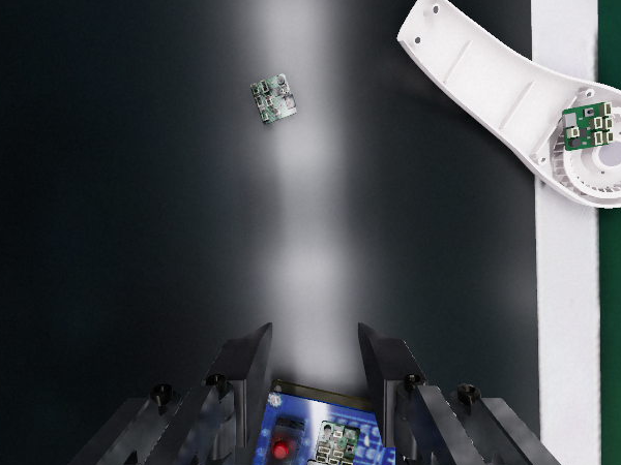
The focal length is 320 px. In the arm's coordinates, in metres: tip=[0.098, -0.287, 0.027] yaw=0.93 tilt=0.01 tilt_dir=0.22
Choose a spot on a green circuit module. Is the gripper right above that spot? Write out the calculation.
Green circuit module: at (589, 131)
Going straight down, the gripper lands at: (315, 292)
Gap right in the picture ≈ 0.157 m
Gap up in the picture ≈ 0.099 m
Picture right, in the arm's axes = (cos(yaw), sin(yaw)) = (cos(0.93), sin(0.93)) = (0.598, 0.802)
Picture up, in the arm's axes = (-sin(yaw), cos(yaw)) = (-0.802, 0.598)
Move = gap right * picture right + gap up * picture up = 0.157 * (0.598, 0.802) + 0.099 * (-0.802, 0.598) = (0.014, 0.185) m
New position = tip + move = (0.098, -0.287) + (0.014, 0.185) = (0.112, -0.102) m
Distance to move = sqrt(0.014^2 + 0.185^2) = 0.186 m
Lined up (within 0.02 m)? 0.186 >= 0.02, so no
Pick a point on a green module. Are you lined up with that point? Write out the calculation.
Green module: at (343, 442)
Going straight down, the gripper lands at: (315, 292)
Gap right in the picture ≈ 0.017 m
Gap up in the picture ≈ -0.087 m
Picture right, in the arm's axes = (cos(yaw), sin(yaw)) = (cos(0.93), sin(0.93)) = (0.598, 0.802)
Picture up, in the arm's axes = (-sin(yaw), cos(yaw)) = (-0.802, 0.598)
Move = gap right * picture right + gap up * picture up = 0.017 * (0.598, 0.802) + (-0.087) * (-0.802, 0.598) = (0.080, -0.038) m
New position = tip + move = (0.098, -0.287) + (0.080, -0.038) = (0.178, -0.325) m
Distance to move = sqrt(0.080^2 + (-0.038)^2) = 0.089 m
Lined up (within 0.02 m)? 0.089 >= 0.02, so no
